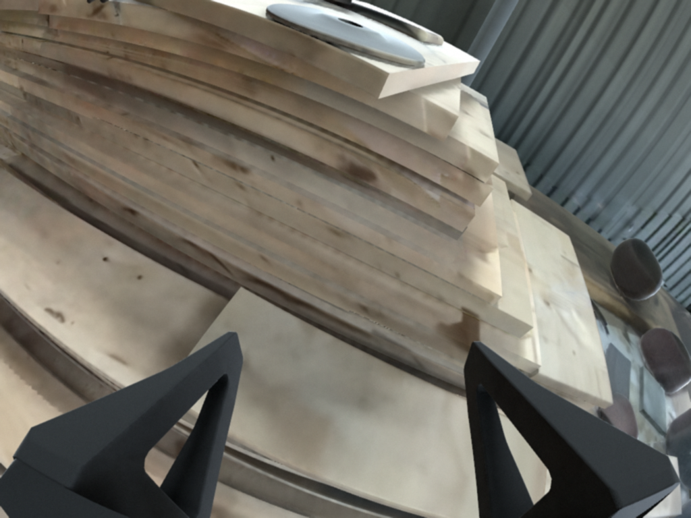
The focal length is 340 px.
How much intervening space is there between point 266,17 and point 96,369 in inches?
10.28

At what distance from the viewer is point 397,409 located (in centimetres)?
23.4

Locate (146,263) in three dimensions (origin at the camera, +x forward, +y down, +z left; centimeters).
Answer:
(26.5, 0.4, 17.4)

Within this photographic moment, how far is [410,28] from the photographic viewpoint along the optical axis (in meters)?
0.26

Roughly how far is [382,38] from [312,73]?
0.05 m

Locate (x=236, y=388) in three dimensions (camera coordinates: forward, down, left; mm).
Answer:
(108, 45, 37)

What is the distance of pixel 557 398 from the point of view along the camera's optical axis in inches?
2.56

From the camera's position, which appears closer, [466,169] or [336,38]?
[336,38]

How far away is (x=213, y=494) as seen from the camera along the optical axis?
0.08m

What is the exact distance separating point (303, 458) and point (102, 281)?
0.698 feet

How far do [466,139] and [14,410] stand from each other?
1.460ft

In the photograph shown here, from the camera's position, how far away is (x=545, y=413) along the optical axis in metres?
0.06

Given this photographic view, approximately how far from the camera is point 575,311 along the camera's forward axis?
39.3cm

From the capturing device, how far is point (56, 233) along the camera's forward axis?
243 millimetres

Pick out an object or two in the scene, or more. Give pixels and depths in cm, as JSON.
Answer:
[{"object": "dark brown rounded block", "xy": [658, 359], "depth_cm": 55.3}, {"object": "grinding disc", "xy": [327, 22], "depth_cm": 16.1}]

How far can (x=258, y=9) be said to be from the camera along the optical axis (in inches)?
6.53

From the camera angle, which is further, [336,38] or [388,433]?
[388,433]

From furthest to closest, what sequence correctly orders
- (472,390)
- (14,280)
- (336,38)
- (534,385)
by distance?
(14,280) → (336,38) → (472,390) → (534,385)
